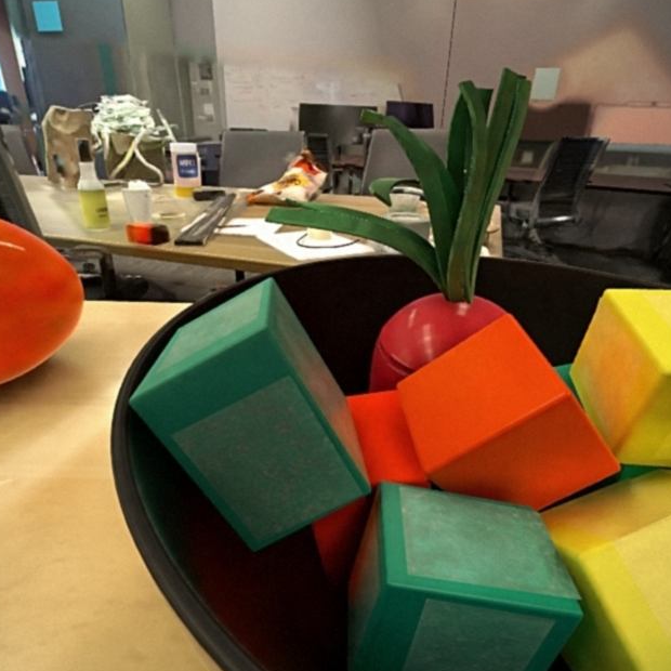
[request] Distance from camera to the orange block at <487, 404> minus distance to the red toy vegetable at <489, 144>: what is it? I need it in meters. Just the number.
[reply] -0.021
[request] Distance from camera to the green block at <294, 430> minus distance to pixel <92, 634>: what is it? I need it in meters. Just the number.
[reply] -0.028
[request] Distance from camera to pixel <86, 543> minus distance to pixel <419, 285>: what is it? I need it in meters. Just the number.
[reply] -0.050
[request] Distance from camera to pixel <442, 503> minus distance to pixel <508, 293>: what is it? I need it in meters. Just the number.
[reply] -0.086
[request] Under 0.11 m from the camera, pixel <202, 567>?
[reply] Yes.
